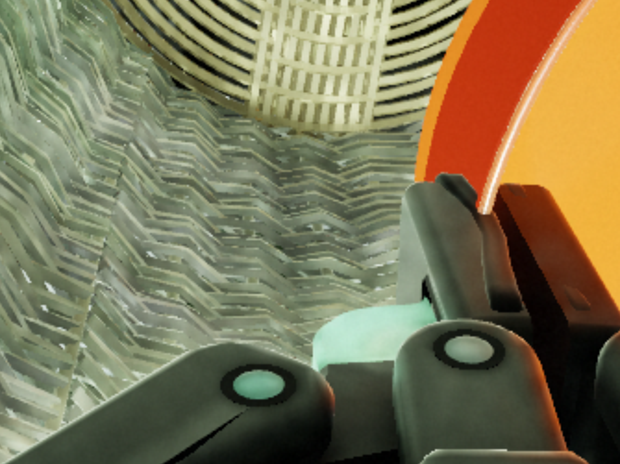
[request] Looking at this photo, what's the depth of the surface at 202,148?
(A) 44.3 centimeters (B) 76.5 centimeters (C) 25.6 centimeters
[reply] (A)
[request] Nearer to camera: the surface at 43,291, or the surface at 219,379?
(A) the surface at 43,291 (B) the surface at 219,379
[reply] (B)
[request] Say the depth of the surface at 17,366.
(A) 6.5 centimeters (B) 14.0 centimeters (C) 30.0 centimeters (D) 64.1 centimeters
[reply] (C)
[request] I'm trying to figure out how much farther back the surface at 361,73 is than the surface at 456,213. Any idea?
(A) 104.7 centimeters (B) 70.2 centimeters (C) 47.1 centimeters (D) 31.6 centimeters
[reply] (D)
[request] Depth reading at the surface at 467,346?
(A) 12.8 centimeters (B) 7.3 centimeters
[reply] (A)
